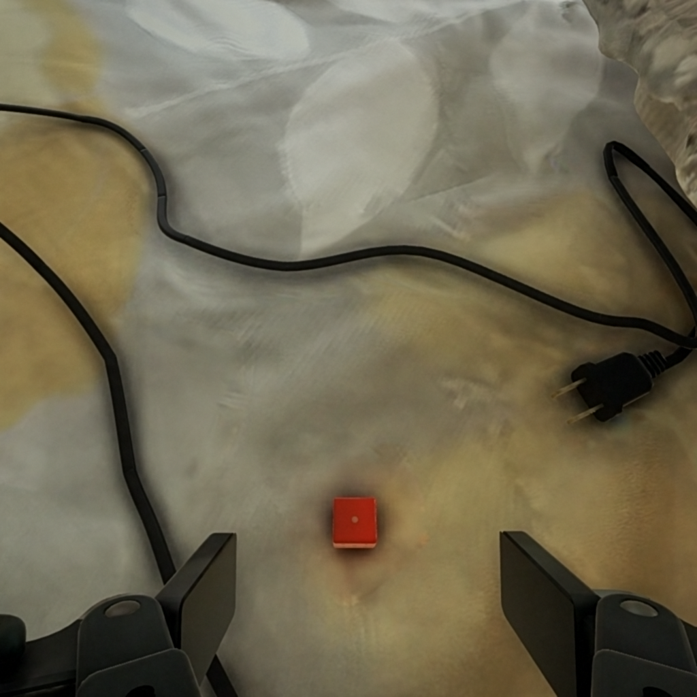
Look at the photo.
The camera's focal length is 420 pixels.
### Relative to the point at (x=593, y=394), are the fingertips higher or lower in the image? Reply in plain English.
In the image, the fingertips appear lower than the point at (x=593, y=394).

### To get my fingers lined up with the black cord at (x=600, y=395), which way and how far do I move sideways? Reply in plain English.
Measured sideways from the fingers, the position of the black cord at (x=600, y=395) is 4.1 in right.

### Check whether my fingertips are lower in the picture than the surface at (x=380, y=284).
Yes.

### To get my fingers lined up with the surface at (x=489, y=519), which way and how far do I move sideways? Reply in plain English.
Measured sideways from the fingers, the position of the surface at (x=489, y=519) is 2.0 in right.

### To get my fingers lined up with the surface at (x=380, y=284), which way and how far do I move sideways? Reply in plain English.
Measured sideways from the fingers, the position of the surface at (x=380, y=284) is 0.4 in right.

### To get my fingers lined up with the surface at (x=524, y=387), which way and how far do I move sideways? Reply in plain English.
Measured sideways from the fingers, the position of the surface at (x=524, y=387) is 3.0 in right.

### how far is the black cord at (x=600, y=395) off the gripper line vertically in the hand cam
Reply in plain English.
The up/down move of the end effector in its own frame that lines it up with the black cord at (x=600, y=395) is 1.7 in up.

